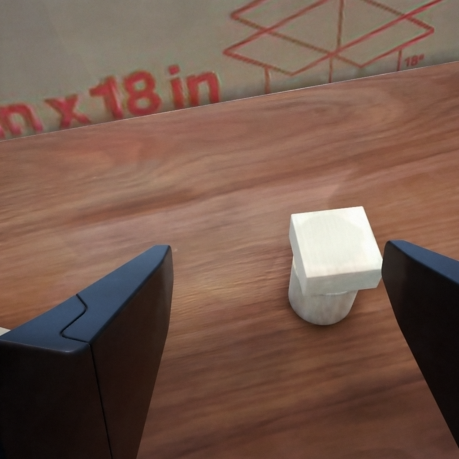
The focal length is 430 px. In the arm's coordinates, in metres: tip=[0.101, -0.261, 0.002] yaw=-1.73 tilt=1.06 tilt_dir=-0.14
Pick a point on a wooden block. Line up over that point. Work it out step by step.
Wooden block: pixel (349, 255)
Going straight down, the gripper lands at: (268, 370)
Offset right in the image ≈ 0.030 m
Offset up in the image ≈ 0.026 m
Image right, in the arm's axes = (cos(yaw), sin(yaw)) = (cos(-1.73), sin(-1.73)) = (-0.159, -0.987)
Image up, in the arm's axes = (-sin(yaw), cos(yaw)) = (0.987, -0.159)
Move = offset right * image right + offset up * image up = 0.030 * (-0.159, -0.987) + 0.026 * (0.987, -0.159) = (0.021, -0.034) m
Target = tip + move = (0.101, -0.261) + (0.021, -0.034) = (0.122, -0.295) m
Distance to move = sqrt(0.021^2 + (-0.034)^2) = 0.040 m
Lined up before moving (within 0.02 m)? 0.040 >= 0.02, so no
